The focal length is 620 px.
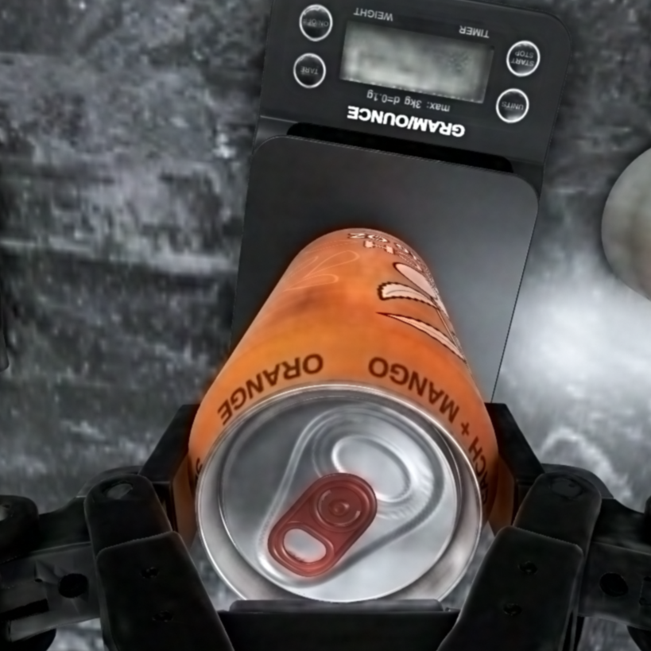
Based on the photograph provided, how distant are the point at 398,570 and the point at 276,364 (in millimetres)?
48

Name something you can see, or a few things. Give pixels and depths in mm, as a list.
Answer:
- orange drink can (300, 426): 116 mm

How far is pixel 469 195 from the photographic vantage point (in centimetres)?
26.7

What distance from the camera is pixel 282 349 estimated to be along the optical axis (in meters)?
0.121

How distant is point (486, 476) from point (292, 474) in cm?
3.8

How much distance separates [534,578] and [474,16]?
0.245 meters

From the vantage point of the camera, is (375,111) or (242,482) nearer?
(242,482)

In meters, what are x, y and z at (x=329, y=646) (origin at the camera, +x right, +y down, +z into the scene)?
(0.001, 0.040, 0.079)

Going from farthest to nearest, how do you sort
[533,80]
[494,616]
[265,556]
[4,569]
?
1. [533,80]
2. [265,556]
3. [4,569]
4. [494,616]

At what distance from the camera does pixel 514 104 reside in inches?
10.51

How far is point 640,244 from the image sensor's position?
0.247m

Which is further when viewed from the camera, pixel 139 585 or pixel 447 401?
pixel 447 401

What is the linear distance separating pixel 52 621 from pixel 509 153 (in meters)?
0.245

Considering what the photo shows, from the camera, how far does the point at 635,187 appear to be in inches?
10.29

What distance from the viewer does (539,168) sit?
0.273 m

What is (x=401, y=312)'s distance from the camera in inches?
5.46

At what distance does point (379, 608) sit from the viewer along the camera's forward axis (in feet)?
0.283

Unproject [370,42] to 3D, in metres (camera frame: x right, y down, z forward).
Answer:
(0.019, -0.122, 0.268)
